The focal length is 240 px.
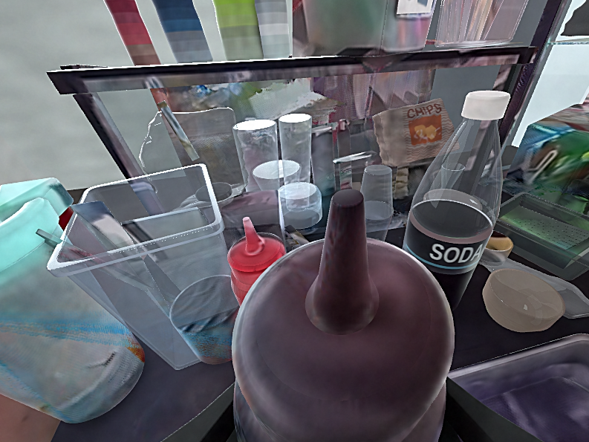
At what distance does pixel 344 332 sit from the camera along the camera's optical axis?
0.05 metres

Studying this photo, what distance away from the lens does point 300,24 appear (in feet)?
1.17

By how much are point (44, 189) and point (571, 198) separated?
2.469ft

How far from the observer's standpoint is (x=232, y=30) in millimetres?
392

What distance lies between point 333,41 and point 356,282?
36.4 centimetres

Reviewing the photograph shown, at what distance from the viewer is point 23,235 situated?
20.1 cm

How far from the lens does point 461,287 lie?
274 mm

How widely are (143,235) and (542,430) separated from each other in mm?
465

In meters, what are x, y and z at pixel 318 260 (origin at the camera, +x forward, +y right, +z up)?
(0.072, 0.008, -0.013)

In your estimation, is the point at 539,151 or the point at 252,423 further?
the point at 539,151

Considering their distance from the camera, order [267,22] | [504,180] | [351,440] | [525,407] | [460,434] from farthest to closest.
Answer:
[504,180] → [267,22] → [525,407] → [460,434] → [351,440]

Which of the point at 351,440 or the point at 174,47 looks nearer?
the point at 351,440

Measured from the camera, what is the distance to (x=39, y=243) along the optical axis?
21.1 cm

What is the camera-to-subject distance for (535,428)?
193 millimetres

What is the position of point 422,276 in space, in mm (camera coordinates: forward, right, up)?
(61, 36, -16)

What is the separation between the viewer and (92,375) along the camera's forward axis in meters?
0.26

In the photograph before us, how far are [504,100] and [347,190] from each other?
238 millimetres
